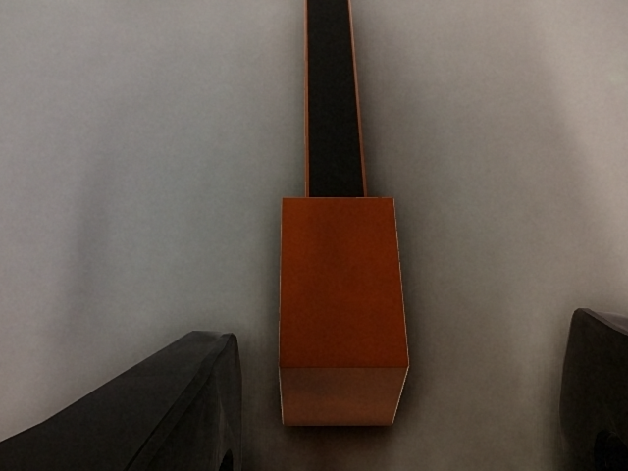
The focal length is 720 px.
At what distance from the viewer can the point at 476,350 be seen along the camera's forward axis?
0.322 feet

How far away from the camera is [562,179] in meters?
0.12

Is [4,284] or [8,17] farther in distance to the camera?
[8,17]

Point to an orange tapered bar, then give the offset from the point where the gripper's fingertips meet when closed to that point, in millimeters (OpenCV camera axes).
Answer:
(336,234), offset (-5, -17, 3)

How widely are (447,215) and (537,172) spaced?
18 millimetres

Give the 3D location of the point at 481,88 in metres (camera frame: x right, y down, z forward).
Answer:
(0.029, -0.026, 0.127)

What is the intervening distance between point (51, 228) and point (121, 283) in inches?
0.60

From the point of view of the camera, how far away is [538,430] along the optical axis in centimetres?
9.2

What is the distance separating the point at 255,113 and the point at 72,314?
46 mm

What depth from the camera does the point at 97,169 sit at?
11.6 centimetres

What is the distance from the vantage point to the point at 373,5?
0.14 m

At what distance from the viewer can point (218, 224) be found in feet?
0.36

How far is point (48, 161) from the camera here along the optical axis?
117mm

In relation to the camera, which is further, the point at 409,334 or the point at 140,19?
the point at 140,19

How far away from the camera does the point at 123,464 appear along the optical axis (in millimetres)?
40

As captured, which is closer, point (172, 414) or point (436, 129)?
point (172, 414)

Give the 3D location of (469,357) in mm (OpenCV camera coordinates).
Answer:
(21, 17, 98)

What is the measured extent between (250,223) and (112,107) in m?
0.04
